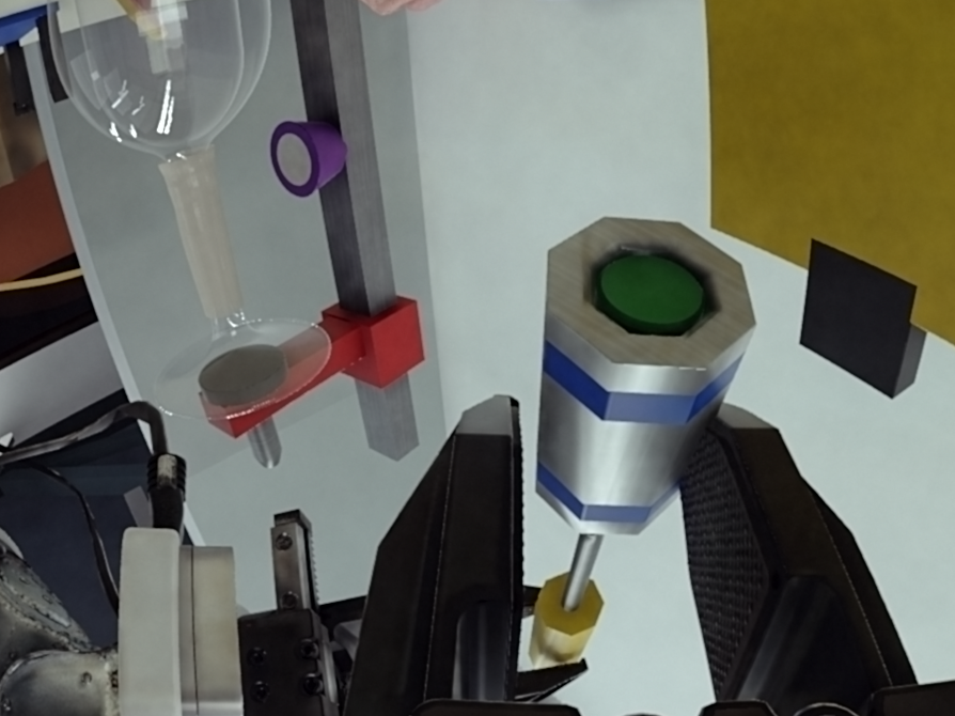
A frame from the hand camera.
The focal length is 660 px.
Prompt: Say the depth of the clear wine glass seen at (131, 12). (Unit: inches)
Response: The depth is 4.9 inches.

Prompt: What direction, left or right, puts the gripper in line with the clear wine glass seen at (131, 12)?
Response: My answer: left.

